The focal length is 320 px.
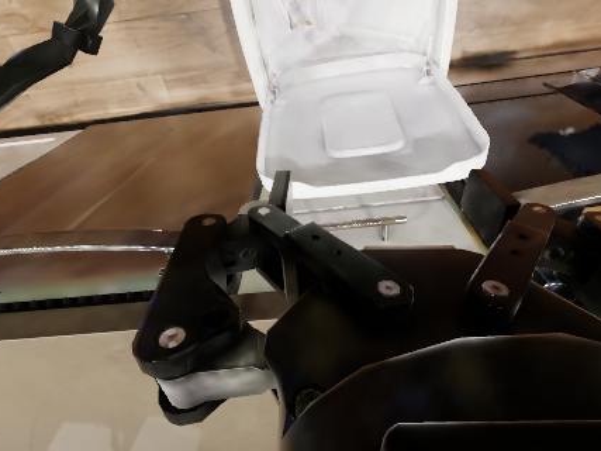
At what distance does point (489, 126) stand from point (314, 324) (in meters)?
0.649

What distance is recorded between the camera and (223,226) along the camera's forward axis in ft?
0.361

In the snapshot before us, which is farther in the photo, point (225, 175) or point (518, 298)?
point (225, 175)

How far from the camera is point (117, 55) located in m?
1.024

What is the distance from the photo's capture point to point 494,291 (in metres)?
0.073

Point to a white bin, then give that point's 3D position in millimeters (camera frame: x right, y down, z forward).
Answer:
[341,107], at (62, -175, 475)

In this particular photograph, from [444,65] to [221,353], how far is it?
0.550 meters

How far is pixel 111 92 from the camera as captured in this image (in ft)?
3.573

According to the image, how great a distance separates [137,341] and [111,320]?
1.102 feet

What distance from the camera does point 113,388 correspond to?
1.337ft

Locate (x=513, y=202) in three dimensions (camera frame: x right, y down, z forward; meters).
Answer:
(0.083, -0.009, 0.120)

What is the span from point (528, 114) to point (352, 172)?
0.470m

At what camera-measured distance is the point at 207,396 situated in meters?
0.079

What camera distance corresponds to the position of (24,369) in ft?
1.267

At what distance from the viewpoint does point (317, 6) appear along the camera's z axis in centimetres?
66.3

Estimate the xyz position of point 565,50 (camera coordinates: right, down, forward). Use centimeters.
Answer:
(82.7, -54.7, 95.7)

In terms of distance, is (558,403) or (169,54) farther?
(169,54)
